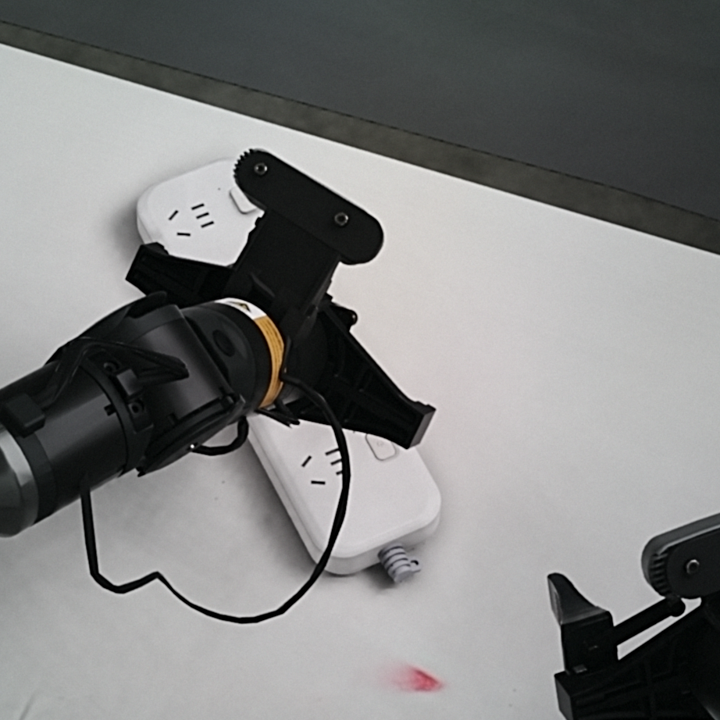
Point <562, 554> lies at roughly 4.6 ft from the camera.
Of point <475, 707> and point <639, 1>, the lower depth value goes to point <475, 707>.
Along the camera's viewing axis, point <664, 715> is 3.9 ft out.
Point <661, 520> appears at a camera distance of 4.7 ft.
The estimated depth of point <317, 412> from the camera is 4.3 ft.
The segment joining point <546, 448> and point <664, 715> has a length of 0.9 ft.
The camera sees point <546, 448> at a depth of 4.7 ft.
